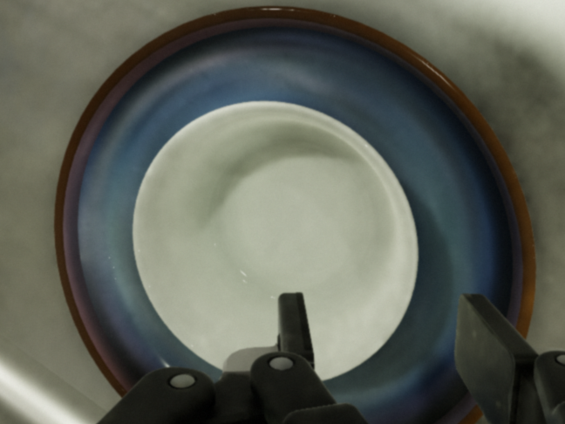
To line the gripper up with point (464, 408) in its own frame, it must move 0.08 m down.
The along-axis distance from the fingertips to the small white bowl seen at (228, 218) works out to 0.13 m.
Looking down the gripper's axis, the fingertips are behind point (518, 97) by 0.11 m.
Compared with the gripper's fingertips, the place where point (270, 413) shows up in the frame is lower.
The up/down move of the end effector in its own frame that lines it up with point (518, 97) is 0.05 m up.
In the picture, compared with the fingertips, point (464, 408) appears lower.
